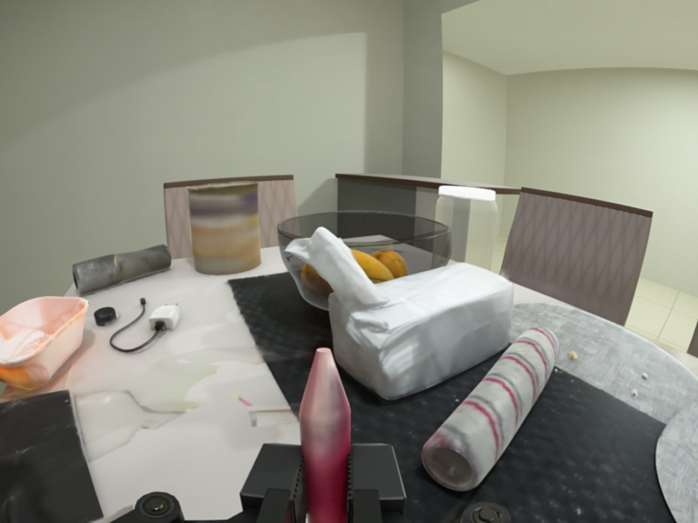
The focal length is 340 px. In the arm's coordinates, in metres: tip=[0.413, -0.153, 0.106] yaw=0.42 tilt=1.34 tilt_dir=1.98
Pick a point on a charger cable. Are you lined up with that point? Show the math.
Charger cable: pixel (158, 329)
Going straight down, the gripper lands: below the image
Gap right in the image ≈ -0.264 m
Gap up in the image ≈ 0.325 m
Image right, in the arm's axes = (cos(yaw), sin(yaw)) = (cos(0.42), sin(0.42)) = (0.913, 0.408)
Image up, in the arm's axes = (-sin(yaw), cos(yaw)) = (-0.408, 0.913)
Move = gap right × image right + gap up × image up = -0.264 × (0.913, 0.408) + 0.325 × (-0.408, 0.913) = (-0.374, 0.189) m
Target = tip + move = (0.413, -0.153) + (-0.374, 0.189) = (0.039, 0.036) m
Length of the move = √((-0.374)² + 0.189²) = 0.419 m
Lined up (within 0.02 m)? 0.419 ≥ 0.02, so no
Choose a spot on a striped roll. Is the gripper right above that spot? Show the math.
Striped roll: pixel (451, 466)
Going straight down, the gripper lands: below the image
Gap right in the image ≈ 0.087 m
Gap up in the image ≈ 0.114 m
Image right, in the arm's axes = (cos(yaw), sin(yaw)) = (cos(0.42), sin(0.42)) = (0.913, 0.408)
Image up, in the arm's axes = (-sin(yaw), cos(yaw)) = (-0.408, 0.913)
Move = gap right × image right + gap up × image up = 0.087 × (0.913, 0.408) + 0.114 × (-0.408, 0.913) = (0.033, 0.140) m
Target = tip + move = (0.413, -0.153) + (0.033, 0.140) = (0.446, -0.013) m
Length of the move = √(0.033² + 0.140²) = 0.144 m
Lined up (within 0.02 m)? 0.144 ≥ 0.02, so no
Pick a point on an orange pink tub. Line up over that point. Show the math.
Orange pink tub: pixel (50, 337)
Going straight down, the gripper lands: below the image
Gap right in the image ≈ -0.342 m
Gap up in the image ≈ 0.189 m
Image right, in the arm's axes = (cos(yaw), sin(yaw)) = (cos(0.42), sin(0.42)) = (0.913, 0.408)
Image up, in the arm's axes = (-sin(yaw), cos(yaw)) = (-0.408, 0.913)
Move = gap right × image right + gap up × image up = -0.342 × (0.913, 0.408) + 0.189 × (-0.408, 0.913) = (-0.389, 0.033) m
Target = tip + move = (0.413, -0.153) + (-0.389, 0.033) = (0.024, -0.120) m
Length of the move = √((-0.389)² + 0.033²) = 0.390 m
Already lined up (within 0.02 m)? 0.390 ≥ 0.02, so no
